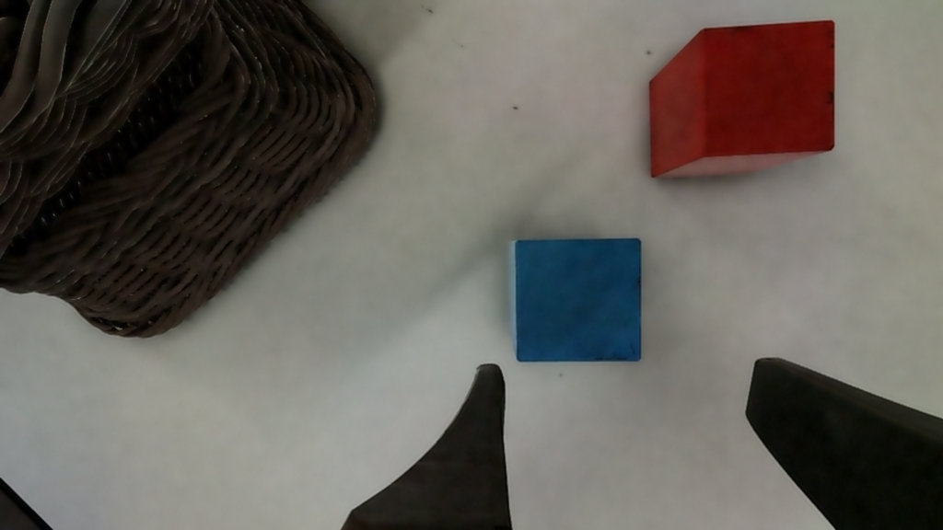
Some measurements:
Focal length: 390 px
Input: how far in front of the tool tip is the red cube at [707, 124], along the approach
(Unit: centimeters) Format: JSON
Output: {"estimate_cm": 5.9}
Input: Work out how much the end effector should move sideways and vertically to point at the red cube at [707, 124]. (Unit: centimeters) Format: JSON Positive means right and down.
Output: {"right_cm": 4.4, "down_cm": -7.7}
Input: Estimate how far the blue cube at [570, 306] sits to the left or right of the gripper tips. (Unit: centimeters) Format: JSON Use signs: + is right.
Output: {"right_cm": -0.8}
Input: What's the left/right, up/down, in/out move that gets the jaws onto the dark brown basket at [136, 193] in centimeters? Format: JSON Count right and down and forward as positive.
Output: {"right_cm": -17.1, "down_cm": -5.2, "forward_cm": 4.1}
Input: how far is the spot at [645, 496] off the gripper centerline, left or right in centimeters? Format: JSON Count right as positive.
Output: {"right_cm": 4.5}
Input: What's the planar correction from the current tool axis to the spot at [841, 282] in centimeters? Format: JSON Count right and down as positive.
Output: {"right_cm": 14.1, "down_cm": -0.2}
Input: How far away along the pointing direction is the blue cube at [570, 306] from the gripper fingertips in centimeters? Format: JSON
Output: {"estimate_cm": 4.1}
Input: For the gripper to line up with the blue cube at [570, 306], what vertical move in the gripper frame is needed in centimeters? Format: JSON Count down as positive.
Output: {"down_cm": -0.8}
